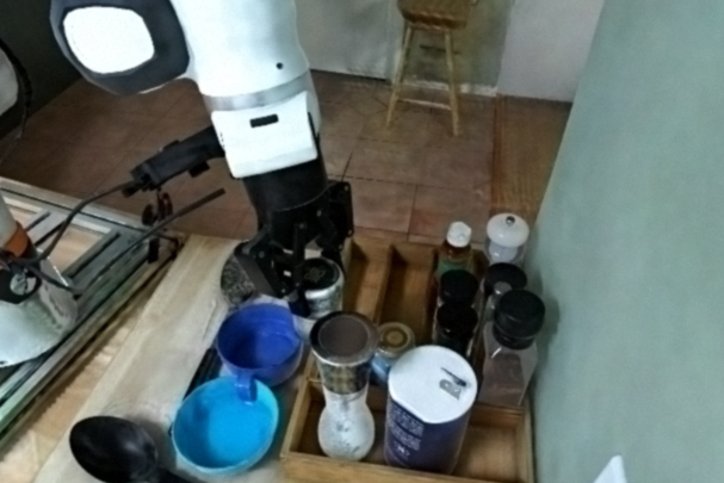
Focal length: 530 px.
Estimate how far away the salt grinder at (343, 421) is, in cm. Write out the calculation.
Physical size ≈ 5.8 cm
Opposite edges: (319, 421), (373, 421)
Apparent size = 373 − 319 = 54 px
Distance = focal length × physical size ÷ apparent size = 530 × 5.8 ÷ 54 = 56.9 cm
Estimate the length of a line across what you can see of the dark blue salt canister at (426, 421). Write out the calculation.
Physical size ≈ 13.1 cm
Opposite edges: (419, 470), (438, 346)
Apparent size = √((438 − 419)² + (470 − 346)²) = 125 px
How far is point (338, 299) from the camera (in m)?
0.54
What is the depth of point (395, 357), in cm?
61.2
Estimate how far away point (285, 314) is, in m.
0.71
